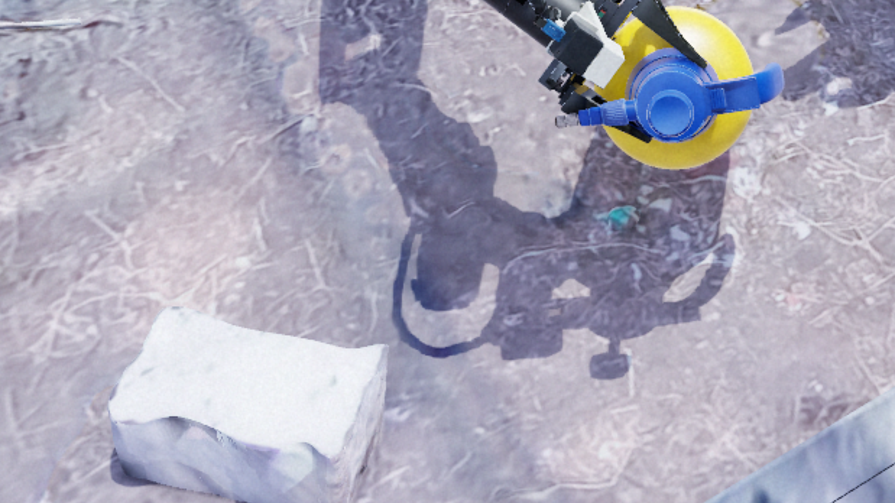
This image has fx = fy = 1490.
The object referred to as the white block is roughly 0.22 m long.
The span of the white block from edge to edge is 0.14 m.
